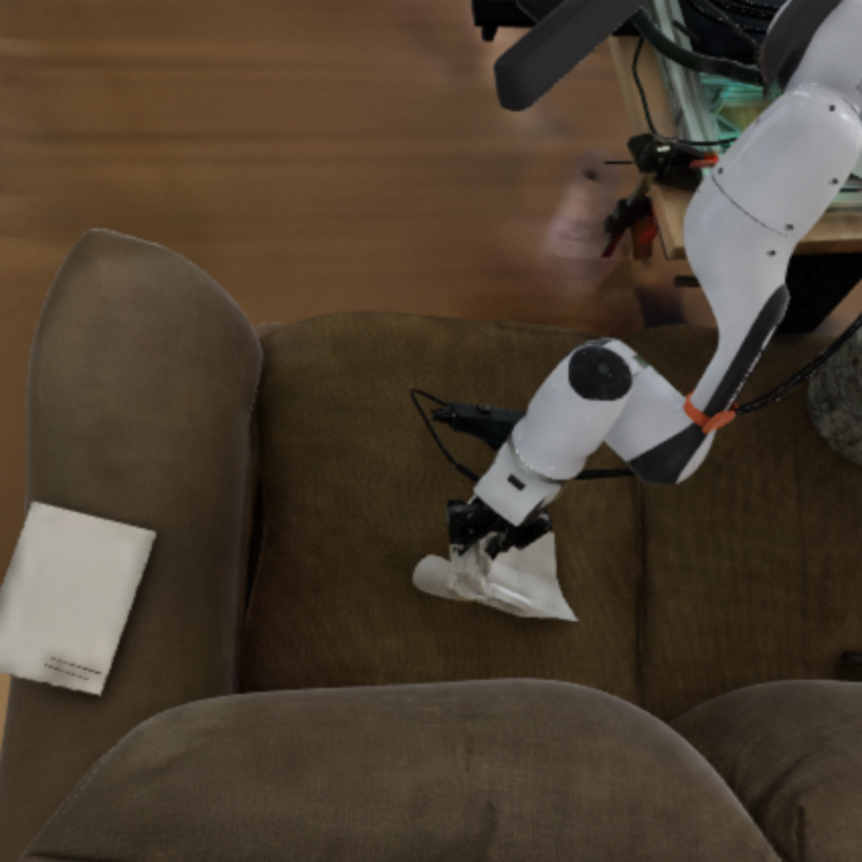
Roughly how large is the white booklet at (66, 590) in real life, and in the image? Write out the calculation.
Real size ≈ 18.1 cm
Edges: (36, 680), (93, 516)
Size in pixels = √((93 − 36)² + (680 − 516)²) = 174 px
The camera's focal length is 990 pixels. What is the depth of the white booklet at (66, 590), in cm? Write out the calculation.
Depth = focal length × real size / size in pixels = 990 × 18.1 / 174 = 103.0 cm
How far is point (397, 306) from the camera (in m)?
2.06
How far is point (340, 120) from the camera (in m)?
2.22
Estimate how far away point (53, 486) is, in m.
1.09
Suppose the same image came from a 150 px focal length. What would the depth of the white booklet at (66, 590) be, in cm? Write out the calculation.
Depth = focal length × real size / size in pixels = 150 × 18.1 / 174 = 15.6 cm
